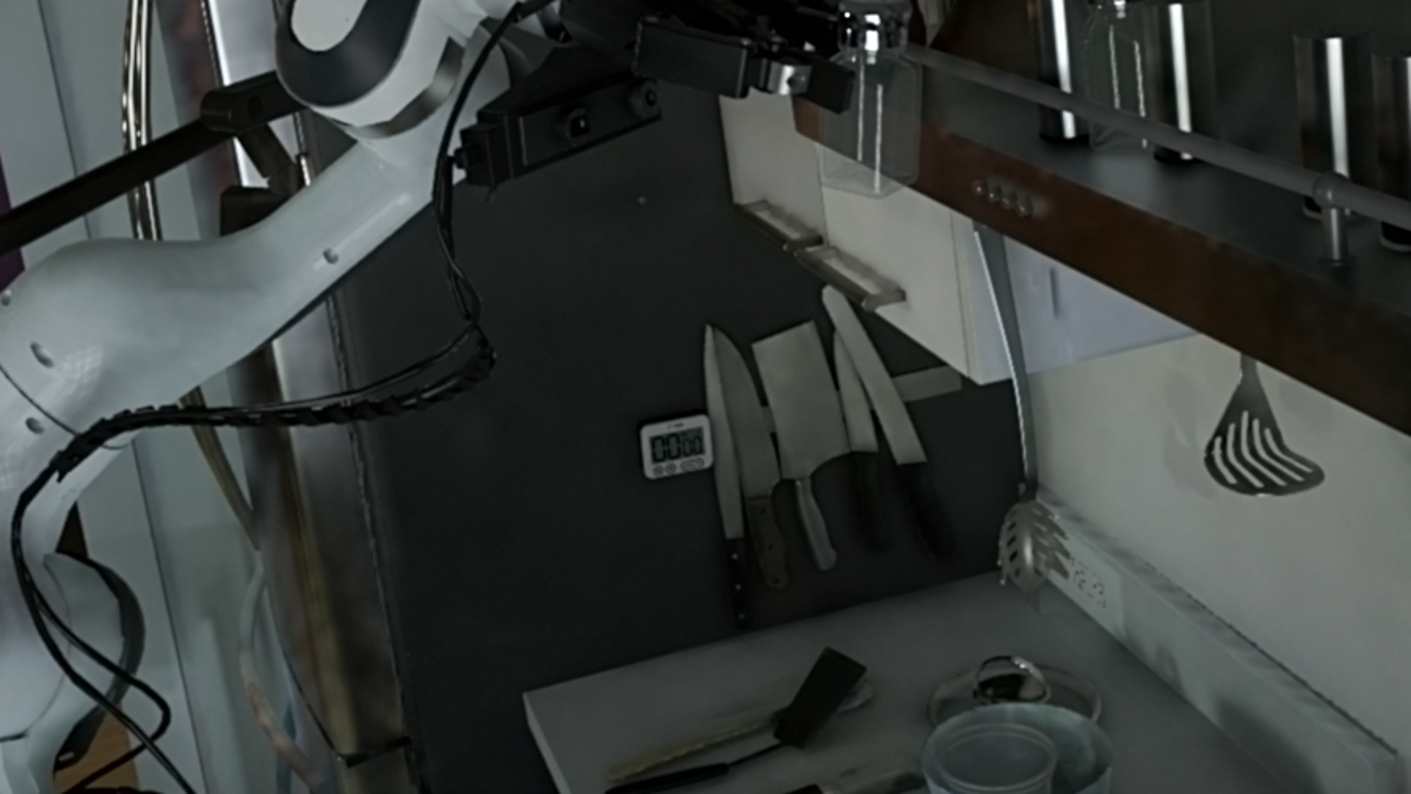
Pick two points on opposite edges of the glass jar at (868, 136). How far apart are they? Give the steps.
Physical span: about 7.1 cm
Edges: (866, 195), (872, 50)
Apparent span = sqrt((872 - 866)^2 + (195 - 50)^2) = 145 px
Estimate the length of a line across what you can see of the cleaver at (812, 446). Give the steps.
Physical span: about 8.3 cm
Edges: (779, 454), (847, 438)
Apparent span = sqrt((847 - 779)^2 + (454 - 438)^2) = 70 px
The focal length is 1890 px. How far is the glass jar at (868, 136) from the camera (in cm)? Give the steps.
Distance from the camera = focal length * physical span / apparent span = 1890 * 7.1 / 145 = 92.5 cm
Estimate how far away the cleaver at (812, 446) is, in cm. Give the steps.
Distance from the camera = focal length * physical span / apparent span = 1890 * 8.3 / 70 = 224.1 cm
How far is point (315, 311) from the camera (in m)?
2.044
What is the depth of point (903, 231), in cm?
160.9
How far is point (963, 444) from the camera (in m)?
2.233
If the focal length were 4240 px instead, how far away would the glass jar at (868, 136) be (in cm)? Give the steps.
Distance from the camera = focal length * physical span / apparent span = 4240 * 7.1 / 145 = 207.6 cm
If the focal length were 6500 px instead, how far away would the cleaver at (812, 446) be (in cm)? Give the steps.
Distance from the camera = focal length * physical span / apparent span = 6500 * 8.3 / 70 = 770.7 cm
